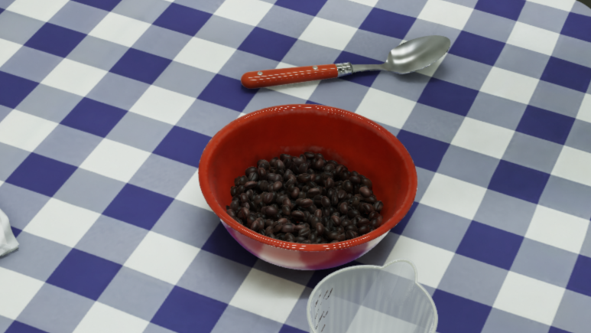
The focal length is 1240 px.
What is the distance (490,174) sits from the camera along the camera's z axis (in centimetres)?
102.0

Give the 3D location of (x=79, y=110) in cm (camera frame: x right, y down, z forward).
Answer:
(-18.3, -4.7, 105.6)

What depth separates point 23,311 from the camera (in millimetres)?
885

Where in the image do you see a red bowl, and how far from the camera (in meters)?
(355, 139), 0.983 meters

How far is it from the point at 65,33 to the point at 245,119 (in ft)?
0.835

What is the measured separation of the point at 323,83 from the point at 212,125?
0.115 metres

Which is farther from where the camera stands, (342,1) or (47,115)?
(342,1)

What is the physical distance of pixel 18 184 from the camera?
38.76 inches

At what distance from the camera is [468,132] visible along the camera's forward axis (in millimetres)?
1059

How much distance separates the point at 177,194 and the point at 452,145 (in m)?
0.238

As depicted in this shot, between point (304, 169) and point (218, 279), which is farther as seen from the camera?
point (304, 169)

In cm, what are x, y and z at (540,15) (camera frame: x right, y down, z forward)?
(23.7, -14.6, 119.8)

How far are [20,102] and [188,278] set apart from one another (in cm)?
25.3

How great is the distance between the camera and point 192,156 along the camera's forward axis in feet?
3.343

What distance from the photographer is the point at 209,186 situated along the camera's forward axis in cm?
91.1

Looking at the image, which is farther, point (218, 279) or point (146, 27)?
point (146, 27)

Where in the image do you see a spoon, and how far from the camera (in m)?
(420, 47), 1.129 m

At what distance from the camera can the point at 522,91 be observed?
1.106 metres

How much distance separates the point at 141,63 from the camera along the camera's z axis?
3.643 ft
